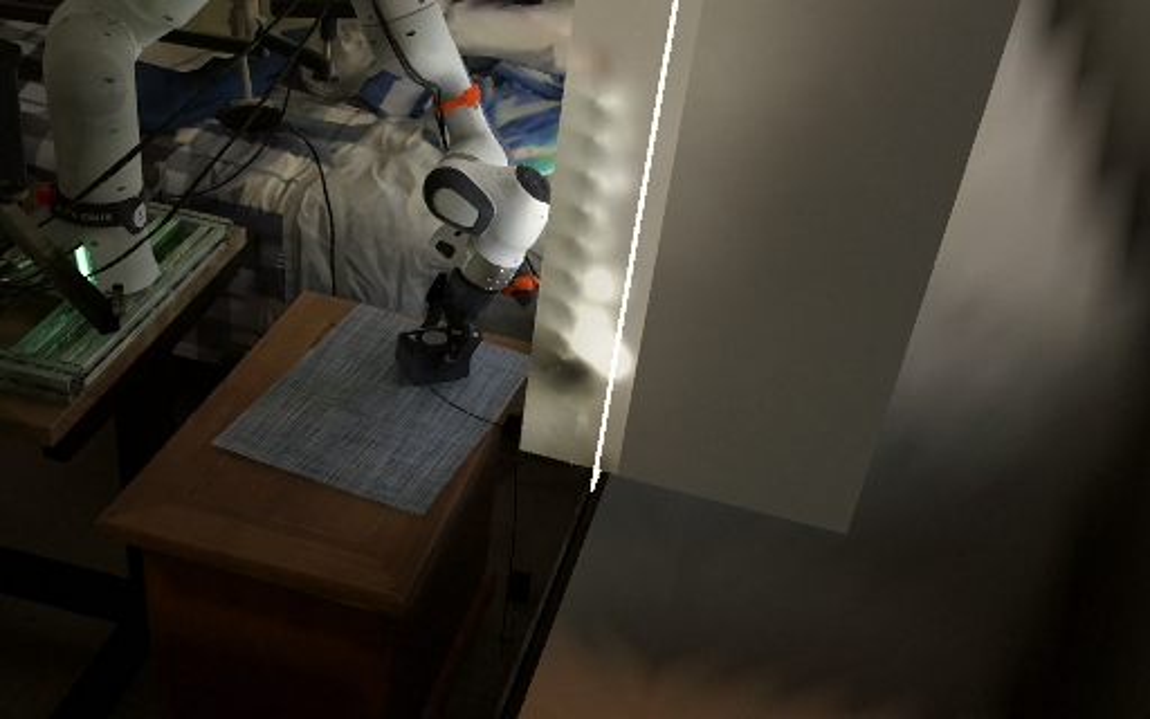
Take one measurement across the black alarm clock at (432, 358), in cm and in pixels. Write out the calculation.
Real size ≈ 8.8 cm
Opposite edges: (428, 328), (436, 383)
Size in the image = √((436 − 428)² + (383 − 328)²) = 56 px
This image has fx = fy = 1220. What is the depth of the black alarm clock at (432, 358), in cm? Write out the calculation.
Distance from the camera = focal length × real size ÷ size in the image = 1220 × 8.8 ÷ 56 = 191.7 cm
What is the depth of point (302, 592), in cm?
159.7
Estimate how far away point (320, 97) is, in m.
2.852
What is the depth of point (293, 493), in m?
1.657
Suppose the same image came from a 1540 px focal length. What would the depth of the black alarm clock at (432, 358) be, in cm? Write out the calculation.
Distance from the camera = focal length × real size ÷ size in the image = 1540 × 8.8 ÷ 56 = 242.0 cm
